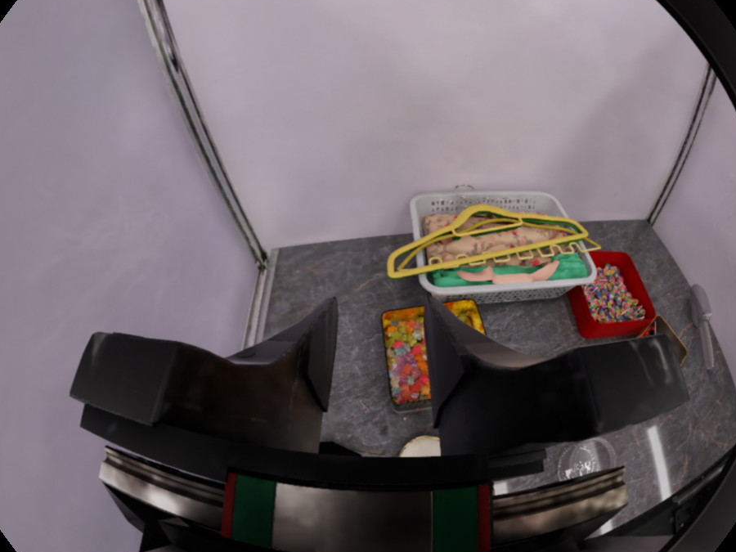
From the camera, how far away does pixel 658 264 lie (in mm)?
564

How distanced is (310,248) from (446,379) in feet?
2.16

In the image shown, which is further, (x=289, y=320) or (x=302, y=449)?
(x=289, y=320)

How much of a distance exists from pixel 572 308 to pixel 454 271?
283mm

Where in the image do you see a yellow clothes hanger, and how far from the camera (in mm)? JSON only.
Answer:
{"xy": [515, 249], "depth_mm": 494}

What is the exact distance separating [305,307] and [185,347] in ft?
1.95

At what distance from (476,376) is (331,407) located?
46.4 centimetres

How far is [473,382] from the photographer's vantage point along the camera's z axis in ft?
0.24

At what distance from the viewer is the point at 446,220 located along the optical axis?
1.923 feet

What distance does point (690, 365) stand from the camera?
0.39 metres

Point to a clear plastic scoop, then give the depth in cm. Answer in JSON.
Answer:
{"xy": [698, 311], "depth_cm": 41.7}

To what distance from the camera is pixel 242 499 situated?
2.5cm

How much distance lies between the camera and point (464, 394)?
0.08 m

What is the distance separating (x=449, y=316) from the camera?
0.366 feet

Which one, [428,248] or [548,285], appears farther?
[428,248]

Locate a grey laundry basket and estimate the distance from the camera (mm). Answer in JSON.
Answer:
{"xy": [461, 290], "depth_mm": 471}

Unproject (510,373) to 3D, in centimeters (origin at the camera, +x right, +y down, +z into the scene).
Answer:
(2.7, 1.8, 5.1)

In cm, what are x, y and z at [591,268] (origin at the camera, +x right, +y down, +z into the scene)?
(41.5, -1.4, 46.4)

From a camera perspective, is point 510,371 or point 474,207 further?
point 474,207

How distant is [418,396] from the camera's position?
0.48m
